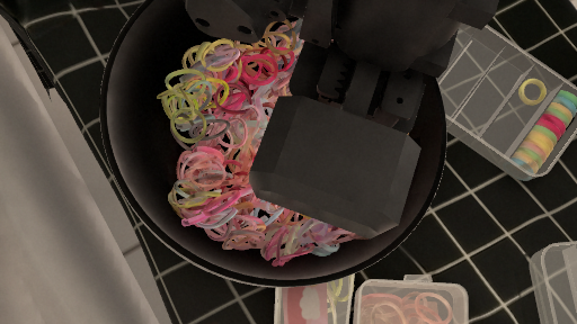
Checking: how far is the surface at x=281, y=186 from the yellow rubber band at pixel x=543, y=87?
26.2 centimeters
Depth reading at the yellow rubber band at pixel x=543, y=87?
38.1 centimeters
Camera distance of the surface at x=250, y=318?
31.4 centimeters
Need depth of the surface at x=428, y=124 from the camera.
30.6 centimeters
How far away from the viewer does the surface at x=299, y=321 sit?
30.1 centimeters
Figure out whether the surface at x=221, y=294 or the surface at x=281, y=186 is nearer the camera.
the surface at x=281, y=186
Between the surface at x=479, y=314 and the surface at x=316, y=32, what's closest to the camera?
the surface at x=316, y=32
